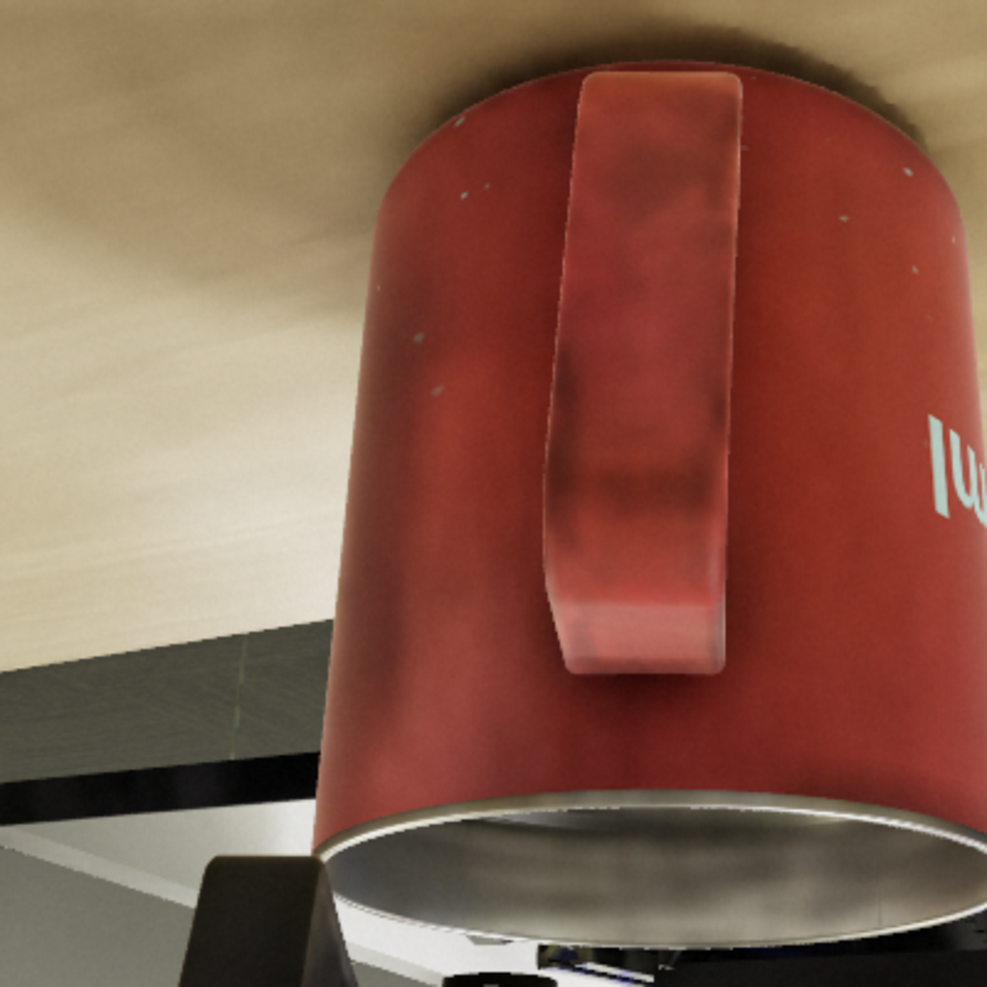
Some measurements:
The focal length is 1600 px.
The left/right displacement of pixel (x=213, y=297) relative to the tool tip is 7 cm to the left.
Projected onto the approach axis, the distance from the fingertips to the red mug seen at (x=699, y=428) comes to 4 cm.
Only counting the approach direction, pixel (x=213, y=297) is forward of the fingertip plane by 14 cm.
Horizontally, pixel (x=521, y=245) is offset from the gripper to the left.
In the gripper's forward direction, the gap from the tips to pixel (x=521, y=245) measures 9 cm.
